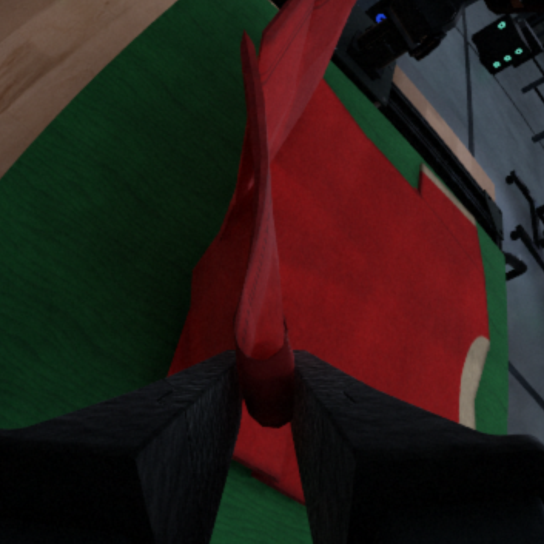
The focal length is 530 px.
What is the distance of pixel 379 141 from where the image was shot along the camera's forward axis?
1.537 ft

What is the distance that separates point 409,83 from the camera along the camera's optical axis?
0.868m

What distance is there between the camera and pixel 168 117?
0.984 feet

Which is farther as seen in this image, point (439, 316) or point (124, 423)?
point (439, 316)

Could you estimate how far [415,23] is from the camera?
0.610 metres

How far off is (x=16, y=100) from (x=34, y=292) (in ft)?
0.699

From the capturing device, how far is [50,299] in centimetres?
21.3

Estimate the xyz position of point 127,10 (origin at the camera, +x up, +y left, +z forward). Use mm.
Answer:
(254, 141, 463)

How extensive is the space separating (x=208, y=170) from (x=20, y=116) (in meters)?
0.161

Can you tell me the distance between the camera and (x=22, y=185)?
0.728 ft

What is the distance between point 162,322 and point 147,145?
0.100 meters

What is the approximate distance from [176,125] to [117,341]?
5.44 inches

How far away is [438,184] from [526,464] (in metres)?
0.484

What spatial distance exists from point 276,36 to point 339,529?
0.464 feet

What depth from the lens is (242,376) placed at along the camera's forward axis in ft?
0.361

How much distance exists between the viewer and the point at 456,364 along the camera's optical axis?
40.9 cm

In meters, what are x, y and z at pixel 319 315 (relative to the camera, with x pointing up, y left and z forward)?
(-0.026, -0.029, 0.318)

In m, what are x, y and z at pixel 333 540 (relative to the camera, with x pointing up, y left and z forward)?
(-0.042, -0.009, 0.075)

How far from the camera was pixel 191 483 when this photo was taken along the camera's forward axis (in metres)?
0.085
